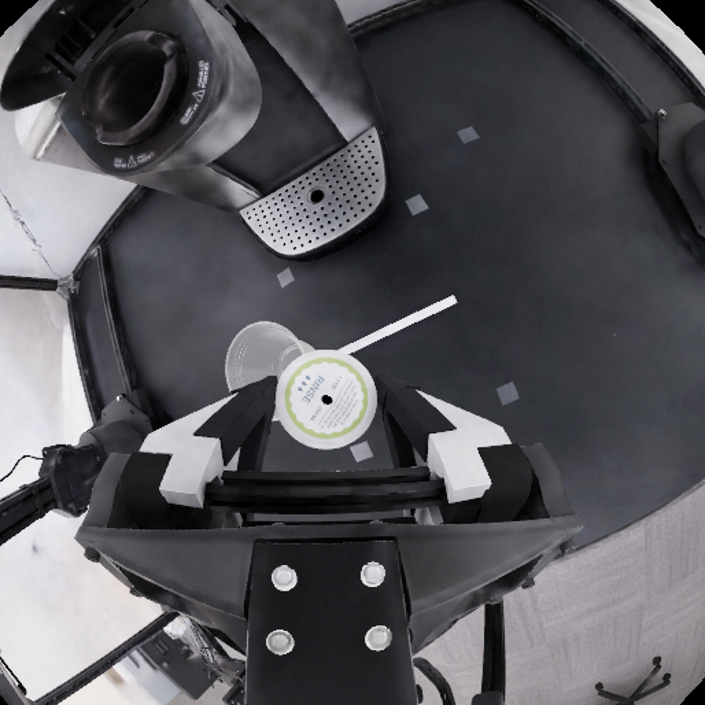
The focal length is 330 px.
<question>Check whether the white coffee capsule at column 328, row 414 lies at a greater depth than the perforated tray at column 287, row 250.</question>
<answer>no</answer>
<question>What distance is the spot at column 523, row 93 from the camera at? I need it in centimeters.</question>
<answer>roughly 27.0 cm</answer>
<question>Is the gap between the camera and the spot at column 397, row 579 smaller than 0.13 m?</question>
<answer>yes</answer>
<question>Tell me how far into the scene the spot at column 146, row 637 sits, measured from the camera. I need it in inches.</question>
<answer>roughly 13.8 in</answer>
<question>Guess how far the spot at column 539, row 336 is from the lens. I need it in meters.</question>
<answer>roughly 0.288 m</answer>
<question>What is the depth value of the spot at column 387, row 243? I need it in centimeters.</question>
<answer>roughly 33.3 cm</answer>
